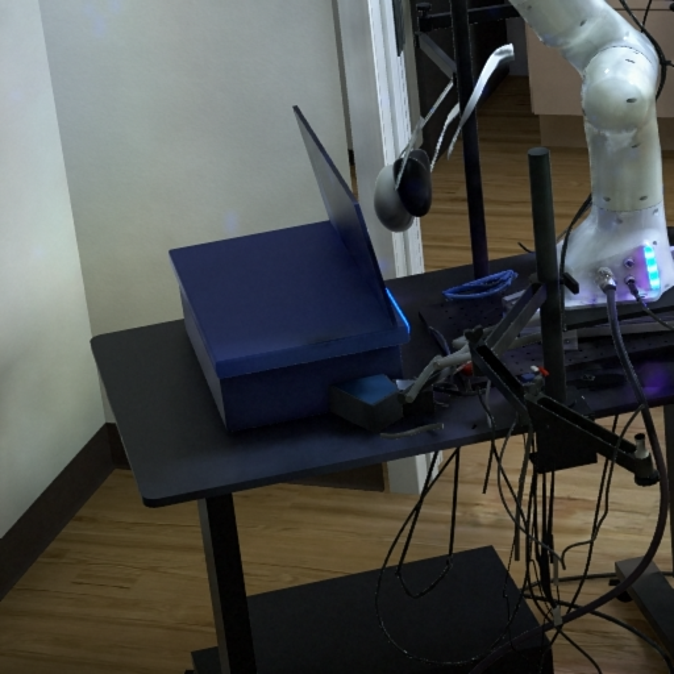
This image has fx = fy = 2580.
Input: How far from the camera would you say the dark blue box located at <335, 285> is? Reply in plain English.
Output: The depth of the dark blue box located at <335, 285> is 394 cm.
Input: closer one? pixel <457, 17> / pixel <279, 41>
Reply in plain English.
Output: Between pixel <457, 17> and pixel <279, 41>, the lens is nearest to pixel <457, 17>.
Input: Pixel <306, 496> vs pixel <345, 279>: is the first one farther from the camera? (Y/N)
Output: Y
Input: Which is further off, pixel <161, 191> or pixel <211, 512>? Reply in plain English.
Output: Comparing how far pixel <161, 191> and pixel <211, 512> are from the camera, the farther is pixel <161, 191>.
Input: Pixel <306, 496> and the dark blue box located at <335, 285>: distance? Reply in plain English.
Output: The segment joining pixel <306, 496> and the dark blue box located at <335, 285> has a length of 128 cm.
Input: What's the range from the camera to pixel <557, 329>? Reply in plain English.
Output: The camera's distance to pixel <557, 329> comes out to 374 cm.
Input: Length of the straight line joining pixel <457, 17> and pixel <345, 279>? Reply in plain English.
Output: Measured in 3D, the distance from pixel <457, 17> to pixel <345, 279> is 45 cm.
